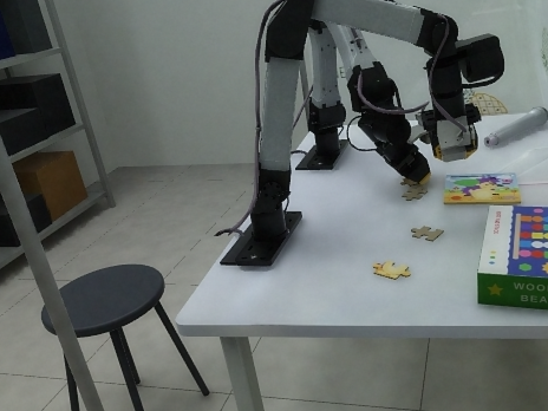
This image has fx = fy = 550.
Prompt: State how much farther from the camera the point at (184, 366) is than the silver tapered cylinder at (533, 116). (in metres) Number only.
Response: 0.57

Prompt: State how much farther from the camera the point at (46, 361) is than the point at (223, 398). (in metres) Number only.
Response: 0.36

Prompt: Based on this photo, what's the distance between the point at (534, 371) and the stool at (95, 297) (metres)? Number only.
Response: 1.30

Prompt: What is the direct line distance between the silver tapered cylinder at (533, 116) and the point at (223, 398) (metres)? Number only.
Response: 1.25

Prompt: I want to know how far the stool at (95, 297) is from the camera. (in metres) Number only.
Response: 1.55

Prompt: How far from the camera would you say the point at (327, 396) is (metres)? Number only.
Response: 1.68

Prompt: How far is the point at (513, 363) from where the picture was taken (metres)? Number only.
Response: 1.65

